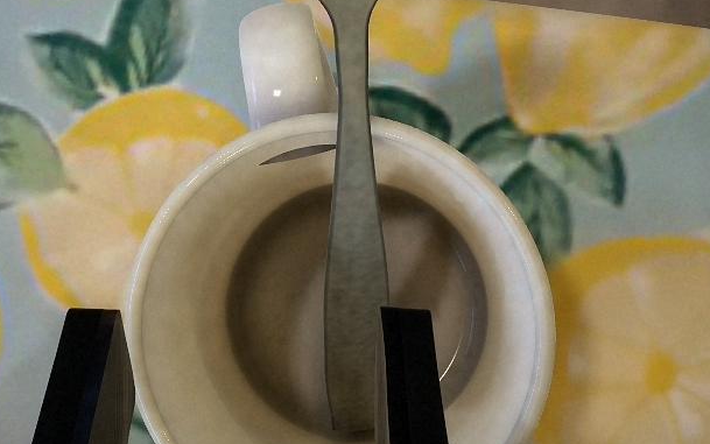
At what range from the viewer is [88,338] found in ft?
0.40

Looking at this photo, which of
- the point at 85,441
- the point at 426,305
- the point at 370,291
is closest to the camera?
the point at 85,441

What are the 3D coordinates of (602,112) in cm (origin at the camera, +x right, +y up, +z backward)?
(7.3, 3.2, -27.8)

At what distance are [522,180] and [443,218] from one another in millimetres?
29

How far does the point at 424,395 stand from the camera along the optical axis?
11.9cm

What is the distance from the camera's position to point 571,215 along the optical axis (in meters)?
0.28

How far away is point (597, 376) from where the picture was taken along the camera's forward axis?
27.4cm

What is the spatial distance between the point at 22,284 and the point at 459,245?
13.4 centimetres

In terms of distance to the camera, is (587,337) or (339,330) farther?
(587,337)

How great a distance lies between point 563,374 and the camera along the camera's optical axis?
10.80 inches

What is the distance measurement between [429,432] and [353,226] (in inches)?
3.40

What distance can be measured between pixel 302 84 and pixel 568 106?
0.11 m

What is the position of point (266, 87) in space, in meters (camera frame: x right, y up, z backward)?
(-0.019, 0.028, -0.196)

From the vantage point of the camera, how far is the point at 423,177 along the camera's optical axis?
21.7cm

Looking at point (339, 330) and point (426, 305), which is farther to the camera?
point (426, 305)

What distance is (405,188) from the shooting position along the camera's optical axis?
0.26 m

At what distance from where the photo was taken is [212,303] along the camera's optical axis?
0.25 meters

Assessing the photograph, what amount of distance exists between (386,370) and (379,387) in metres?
0.01

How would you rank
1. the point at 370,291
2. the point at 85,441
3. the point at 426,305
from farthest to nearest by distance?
the point at 426,305
the point at 370,291
the point at 85,441

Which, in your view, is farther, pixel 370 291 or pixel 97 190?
pixel 97 190

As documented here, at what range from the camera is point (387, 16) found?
0.932 feet

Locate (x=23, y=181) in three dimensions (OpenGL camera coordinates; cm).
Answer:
(-10.3, 1.3, -28.6)

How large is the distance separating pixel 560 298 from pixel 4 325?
167 mm
